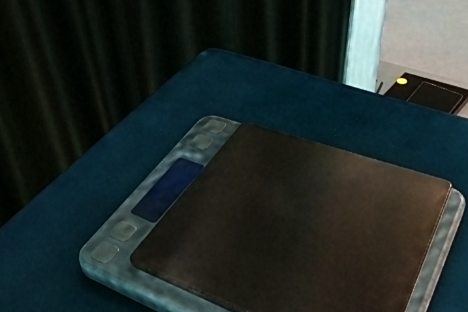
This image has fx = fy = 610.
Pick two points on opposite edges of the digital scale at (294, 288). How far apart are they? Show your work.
Real size ~ 12.4 cm
Edge pixels: (152, 172), (427, 308)
Size in the image = sqrt((427 - 152)**2 + (308 - 172)**2) = 307 px
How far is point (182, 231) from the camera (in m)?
0.239
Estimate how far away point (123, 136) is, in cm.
31.4
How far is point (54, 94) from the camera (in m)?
0.593
